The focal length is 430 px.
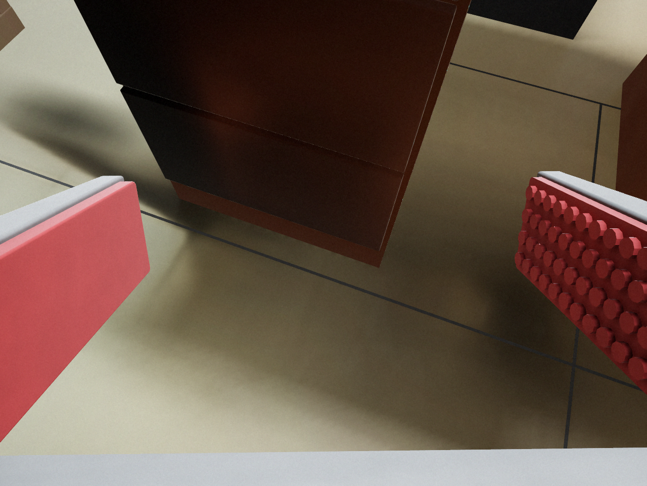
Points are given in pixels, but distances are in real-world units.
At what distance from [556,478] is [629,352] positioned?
0.052 metres

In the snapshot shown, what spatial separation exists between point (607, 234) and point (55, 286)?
3.33 inches

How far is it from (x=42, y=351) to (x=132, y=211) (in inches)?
1.44

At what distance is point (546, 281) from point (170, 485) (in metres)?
0.081

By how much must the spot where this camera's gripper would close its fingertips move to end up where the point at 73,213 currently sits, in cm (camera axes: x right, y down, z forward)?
(-4.2, 0.4, -3.9)

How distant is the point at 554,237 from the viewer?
8.1cm

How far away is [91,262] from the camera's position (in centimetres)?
7.4

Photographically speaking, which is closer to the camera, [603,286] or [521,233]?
[603,286]

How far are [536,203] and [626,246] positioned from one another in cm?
2.7

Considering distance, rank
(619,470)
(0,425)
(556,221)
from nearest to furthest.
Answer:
(619,470), (0,425), (556,221)

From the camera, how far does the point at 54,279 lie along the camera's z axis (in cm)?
6.4

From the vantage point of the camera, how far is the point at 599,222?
0.224 ft

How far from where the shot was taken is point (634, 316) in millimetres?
61

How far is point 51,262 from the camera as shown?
6.3cm

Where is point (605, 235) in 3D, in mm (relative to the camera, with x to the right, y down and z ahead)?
(44, -1, 67)

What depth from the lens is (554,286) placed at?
0.267 feet

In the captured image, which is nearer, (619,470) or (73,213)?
(619,470)

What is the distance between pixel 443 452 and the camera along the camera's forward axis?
24 millimetres

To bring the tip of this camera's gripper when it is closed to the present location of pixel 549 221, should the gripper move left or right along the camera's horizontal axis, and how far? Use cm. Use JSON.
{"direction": "right", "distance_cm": 4.3}

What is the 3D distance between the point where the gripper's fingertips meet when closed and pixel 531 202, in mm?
46

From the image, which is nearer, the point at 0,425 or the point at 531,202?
the point at 0,425

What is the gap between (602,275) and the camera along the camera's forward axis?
6.7 centimetres

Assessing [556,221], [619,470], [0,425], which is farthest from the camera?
[556,221]

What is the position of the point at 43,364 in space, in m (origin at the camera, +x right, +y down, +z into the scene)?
(-0.040, 0.017, 0.061)

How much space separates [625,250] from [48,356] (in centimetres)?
8.6

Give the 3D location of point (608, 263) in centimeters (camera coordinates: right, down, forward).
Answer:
(4.4, 0.3, 6.6)
